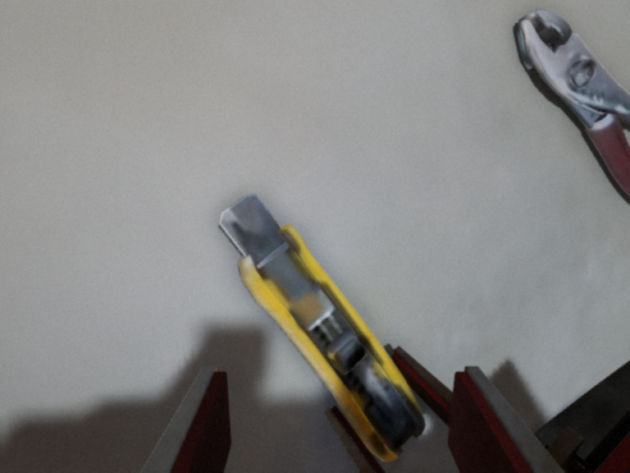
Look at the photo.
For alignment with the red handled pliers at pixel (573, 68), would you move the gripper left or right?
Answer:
right
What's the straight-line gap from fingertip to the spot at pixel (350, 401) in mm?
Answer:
88
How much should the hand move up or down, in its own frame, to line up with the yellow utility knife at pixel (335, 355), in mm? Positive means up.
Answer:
-27
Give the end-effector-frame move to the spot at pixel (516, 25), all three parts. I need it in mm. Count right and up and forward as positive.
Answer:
(109, 133, 154)
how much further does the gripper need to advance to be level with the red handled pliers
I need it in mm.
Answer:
152
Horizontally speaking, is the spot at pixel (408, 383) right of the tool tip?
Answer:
Yep
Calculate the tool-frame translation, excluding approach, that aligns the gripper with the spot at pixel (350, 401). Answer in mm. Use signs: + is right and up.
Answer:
(10, -52)
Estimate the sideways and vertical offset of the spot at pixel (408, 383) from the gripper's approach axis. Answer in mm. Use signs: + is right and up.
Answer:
(42, -54)
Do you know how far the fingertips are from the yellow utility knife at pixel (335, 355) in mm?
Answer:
76
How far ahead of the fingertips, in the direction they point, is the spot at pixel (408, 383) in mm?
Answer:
87
